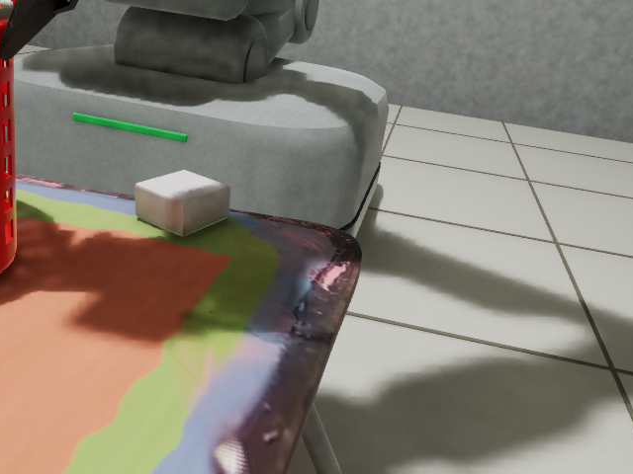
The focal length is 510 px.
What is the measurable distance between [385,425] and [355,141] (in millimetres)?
364

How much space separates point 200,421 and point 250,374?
34 mm

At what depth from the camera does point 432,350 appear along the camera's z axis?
2.244ft

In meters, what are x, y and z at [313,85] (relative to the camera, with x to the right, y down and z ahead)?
(-0.005, -0.236, 0.793)

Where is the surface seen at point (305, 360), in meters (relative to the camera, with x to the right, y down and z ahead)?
(-0.005, 0.058, 0.240)

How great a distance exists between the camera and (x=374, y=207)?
1100 mm

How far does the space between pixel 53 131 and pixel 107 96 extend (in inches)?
3.65

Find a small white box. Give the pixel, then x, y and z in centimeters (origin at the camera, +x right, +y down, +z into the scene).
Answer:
[205, 202], at (-7.5, -2.3, 34.1)

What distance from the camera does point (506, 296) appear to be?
2.727ft

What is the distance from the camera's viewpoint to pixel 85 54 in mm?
784

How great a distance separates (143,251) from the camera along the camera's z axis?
1.029ft

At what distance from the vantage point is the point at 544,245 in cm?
102.9

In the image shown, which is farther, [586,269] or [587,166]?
[587,166]

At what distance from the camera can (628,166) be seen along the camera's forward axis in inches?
65.35

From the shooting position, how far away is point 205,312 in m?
0.264

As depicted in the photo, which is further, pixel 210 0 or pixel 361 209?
pixel 361 209

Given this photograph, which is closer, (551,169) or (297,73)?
(297,73)

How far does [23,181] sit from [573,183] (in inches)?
55.36
